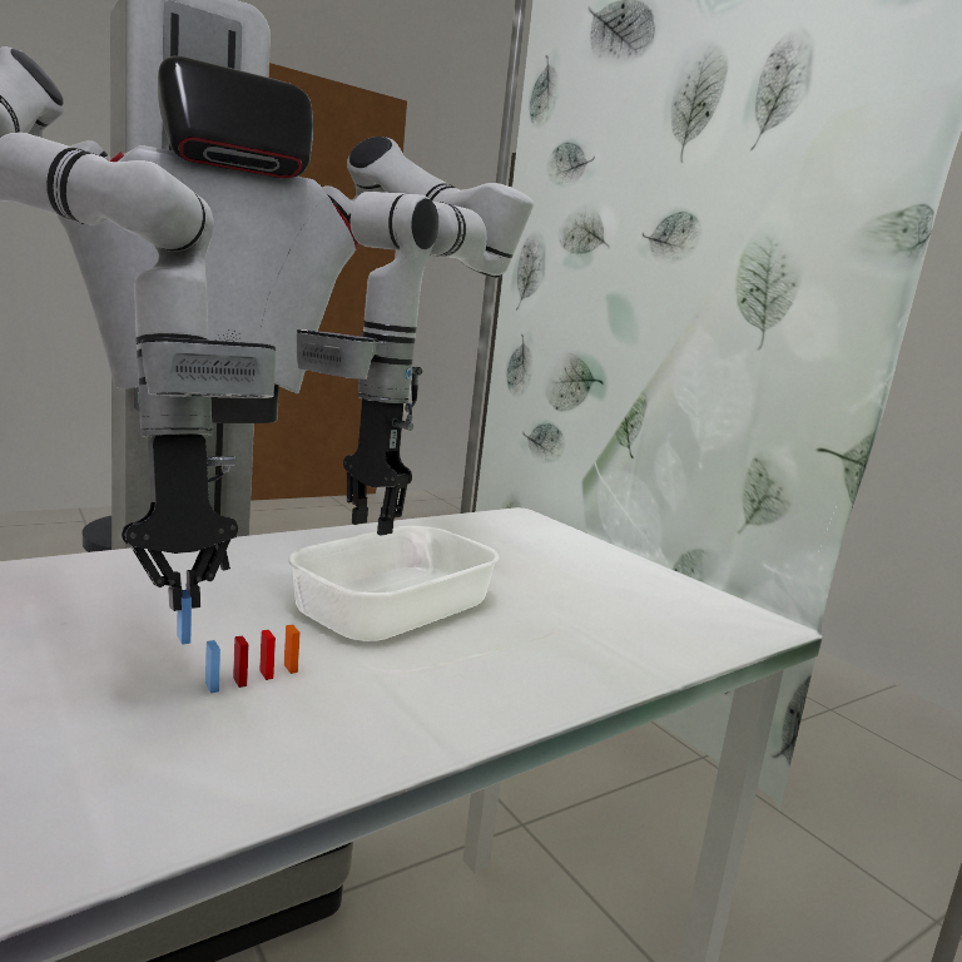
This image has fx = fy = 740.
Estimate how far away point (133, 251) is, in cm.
89.7
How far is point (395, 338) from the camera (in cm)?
78.3
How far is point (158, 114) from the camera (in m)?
1.02
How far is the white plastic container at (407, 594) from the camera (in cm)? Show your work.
True size ≈ 24.3 cm
Edge pixels: (295, 604), (498, 559)
Size in pixels = √((498 − 295)² + (604 − 559)²) = 208 px
Distance from the camera = focal length × true size / size in pixels = 740 × 24.3 / 208 = 86.5 cm
